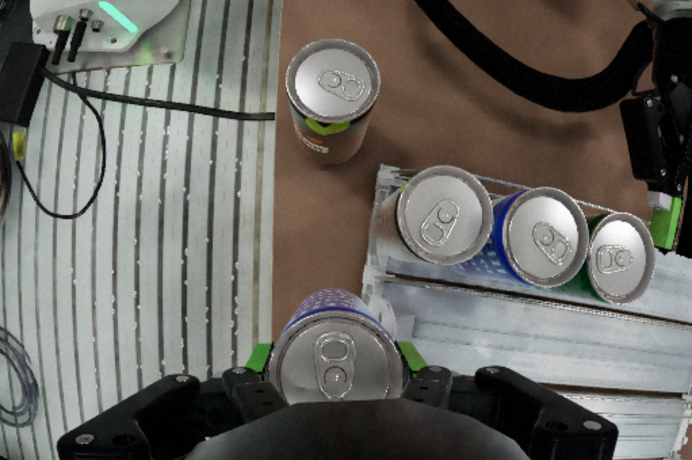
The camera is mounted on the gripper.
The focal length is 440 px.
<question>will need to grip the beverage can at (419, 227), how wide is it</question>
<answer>Approximately 5.1 centimetres</answer>
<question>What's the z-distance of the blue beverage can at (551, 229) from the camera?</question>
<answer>Approximately 20.7 centimetres</answer>
